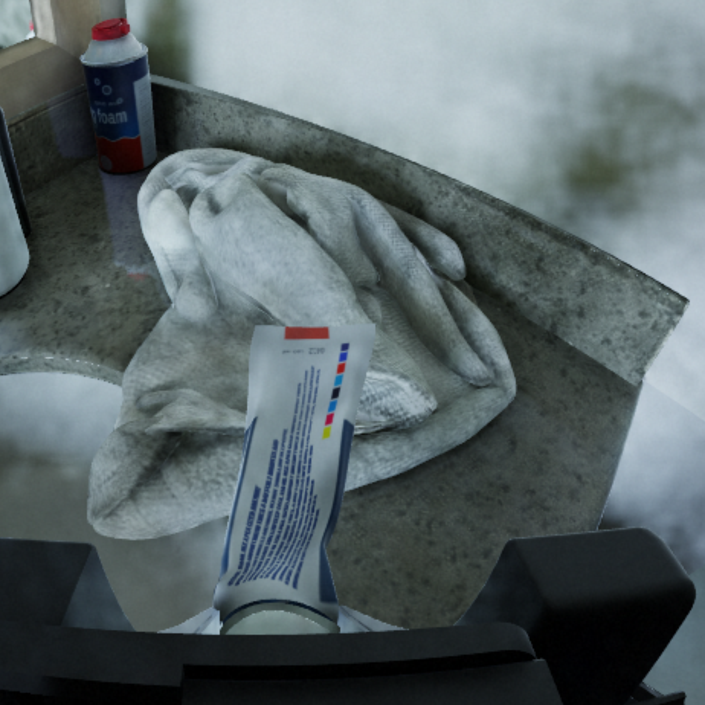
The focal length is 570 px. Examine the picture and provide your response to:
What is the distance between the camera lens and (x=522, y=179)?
0.388 meters

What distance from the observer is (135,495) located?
11.77 inches

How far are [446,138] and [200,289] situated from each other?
209 mm

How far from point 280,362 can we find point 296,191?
7.12 inches

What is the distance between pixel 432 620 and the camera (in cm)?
27.2

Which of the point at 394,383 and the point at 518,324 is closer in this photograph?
the point at 394,383

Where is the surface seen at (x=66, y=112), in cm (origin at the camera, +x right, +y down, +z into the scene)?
(-26.4, -23.9, 47.0)

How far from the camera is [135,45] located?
1.435ft

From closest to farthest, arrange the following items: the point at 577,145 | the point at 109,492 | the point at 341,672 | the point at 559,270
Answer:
the point at 341,672 → the point at 109,492 → the point at 577,145 → the point at 559,270

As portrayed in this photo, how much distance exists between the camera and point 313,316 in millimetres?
334

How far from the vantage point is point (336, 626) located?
0.138 meters

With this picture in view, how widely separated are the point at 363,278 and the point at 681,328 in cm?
23.6

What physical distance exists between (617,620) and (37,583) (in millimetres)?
55

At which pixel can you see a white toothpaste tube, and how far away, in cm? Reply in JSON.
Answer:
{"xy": [295, 566], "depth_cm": 15.0}

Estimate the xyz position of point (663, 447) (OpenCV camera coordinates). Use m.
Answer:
(0.268, 0.074, 0.439)

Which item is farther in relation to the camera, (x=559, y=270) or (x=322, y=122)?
(x=322, y=122)

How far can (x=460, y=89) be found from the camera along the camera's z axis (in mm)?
373

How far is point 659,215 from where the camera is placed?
34.3cm

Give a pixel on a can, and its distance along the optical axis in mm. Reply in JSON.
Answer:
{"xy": [133, 136], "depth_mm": 486}
